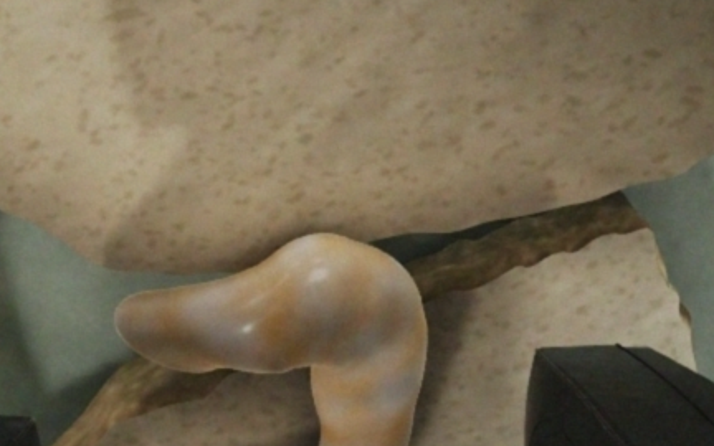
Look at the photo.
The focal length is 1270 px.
[request] In this picture, how far from the camera is the shrimp at pixel <334, 299> (centimeters)?
[reply] Somewhere near 15.2 centimeters.
[request] Looking at this photo, what's the depth of the spot at <711, 37> (centimeters)?
[reply] Maybe 14.5 centimeters.
[request] What's the 3D distance the spot at <711, 37> to the shrimp at pixel <334, 299> (centimeters)?
[reply] About 5.3 centimeters, straight-line.
[request] Please report the distance between the lens and the spot at <412, 15>. Answer in centimeters.
[reply] I'd estimate 14.3 centimeters.
[request] Please compute the straight-line distance between the spot at <109, 86> and the spot at <688, 108>. Answer in centimeters.
[reply] They're about 6.8 centimeters apart.
[request] Give an estimate of the distance between the spot at <91, 304> and the spot at <331, 240>. Answer in centimeters.
[reply] Estimated: 6.7 centimeters.
[request] Between the spot at <688, 108> and the spot at <91, 304>, which is nearer the lens?
[reply] The spot at <688, 108> sits closer.
[request] Could you check which is nearer to the camera, the spot at <109, 86> or the spot at <450, 385>?
[reply] The spot at <109, 86> is the nearer one.
